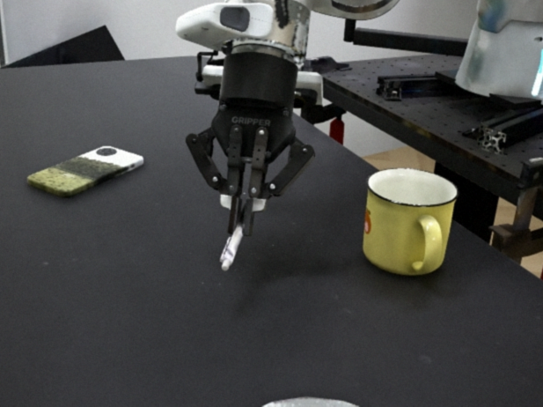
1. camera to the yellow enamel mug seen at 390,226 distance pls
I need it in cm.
~72.4 centimeters.
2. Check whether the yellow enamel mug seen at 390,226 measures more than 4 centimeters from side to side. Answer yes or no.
Yes.
